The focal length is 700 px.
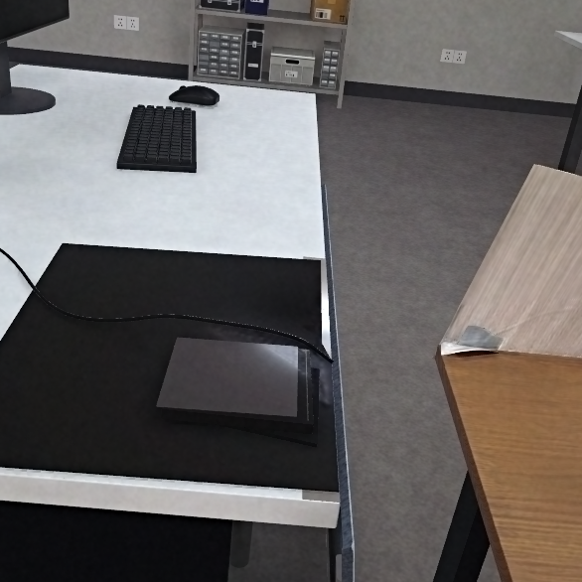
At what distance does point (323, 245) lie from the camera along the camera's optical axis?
3.145 feet

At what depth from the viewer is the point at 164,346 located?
27.59 inches

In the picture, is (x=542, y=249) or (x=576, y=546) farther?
(x=542, y=249)

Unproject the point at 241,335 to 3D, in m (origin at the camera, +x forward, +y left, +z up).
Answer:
(0.732, 0.052, -0.046)

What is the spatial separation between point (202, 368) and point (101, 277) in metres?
0.234

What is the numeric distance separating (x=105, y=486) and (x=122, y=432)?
5.6 centimetres

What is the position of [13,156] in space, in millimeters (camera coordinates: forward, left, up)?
(1153, 460, 223)

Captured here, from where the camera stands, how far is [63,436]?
0.572 meters

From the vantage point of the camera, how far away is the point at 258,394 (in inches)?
24.38

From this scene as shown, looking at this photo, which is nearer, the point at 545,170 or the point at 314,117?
the point at 545,170

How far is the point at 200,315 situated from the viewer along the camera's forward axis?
0.760 metres

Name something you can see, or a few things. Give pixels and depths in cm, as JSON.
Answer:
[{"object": "keyboard", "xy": [161, 146], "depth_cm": 120.9}, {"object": "computer mouse", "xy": [196, 91], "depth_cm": 153.9}]

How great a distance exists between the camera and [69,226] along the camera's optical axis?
93.3 cm

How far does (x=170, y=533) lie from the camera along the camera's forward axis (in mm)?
829

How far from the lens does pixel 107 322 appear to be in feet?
2.394

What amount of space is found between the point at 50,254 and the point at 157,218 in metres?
0.178

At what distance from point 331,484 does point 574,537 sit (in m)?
0.195
